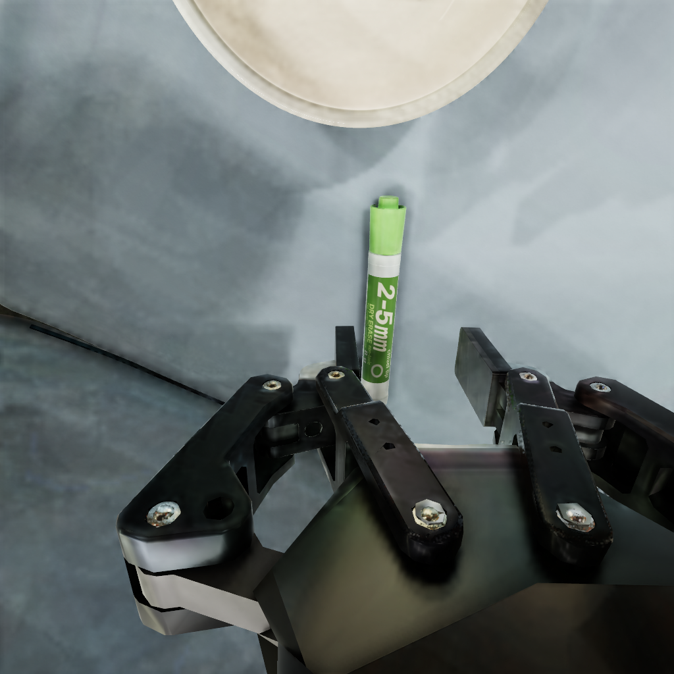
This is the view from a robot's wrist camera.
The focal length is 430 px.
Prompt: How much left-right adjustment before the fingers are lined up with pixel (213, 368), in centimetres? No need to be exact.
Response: left by 10 centimetres

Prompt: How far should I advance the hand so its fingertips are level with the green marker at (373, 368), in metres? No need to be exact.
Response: around 0.06 metres

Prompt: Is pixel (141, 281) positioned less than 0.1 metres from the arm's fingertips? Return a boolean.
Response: false

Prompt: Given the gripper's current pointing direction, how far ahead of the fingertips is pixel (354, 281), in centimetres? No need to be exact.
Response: around 7 centimetres

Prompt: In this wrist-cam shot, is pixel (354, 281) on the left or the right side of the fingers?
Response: left

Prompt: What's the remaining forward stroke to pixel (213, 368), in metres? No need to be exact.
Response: around 0.07 metres

